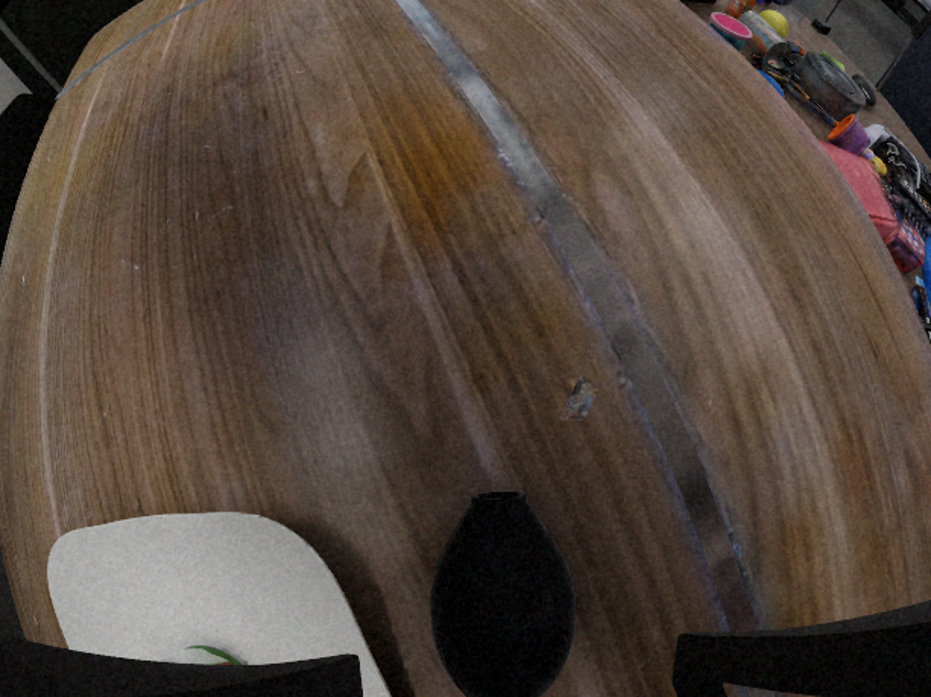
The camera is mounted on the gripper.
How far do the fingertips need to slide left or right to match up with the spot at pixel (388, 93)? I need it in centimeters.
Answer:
7.1 left
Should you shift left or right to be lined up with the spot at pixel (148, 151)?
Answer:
left
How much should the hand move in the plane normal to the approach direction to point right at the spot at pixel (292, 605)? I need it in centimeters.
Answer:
9.0 left, 1.7 down
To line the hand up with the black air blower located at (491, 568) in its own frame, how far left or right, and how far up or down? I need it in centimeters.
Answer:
0.6 left, 1.6 up
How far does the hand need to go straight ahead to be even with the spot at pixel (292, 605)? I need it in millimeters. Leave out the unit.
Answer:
73
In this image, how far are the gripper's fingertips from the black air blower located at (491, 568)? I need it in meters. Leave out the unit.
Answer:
0.044
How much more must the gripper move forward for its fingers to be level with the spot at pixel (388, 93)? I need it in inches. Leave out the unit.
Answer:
4.2
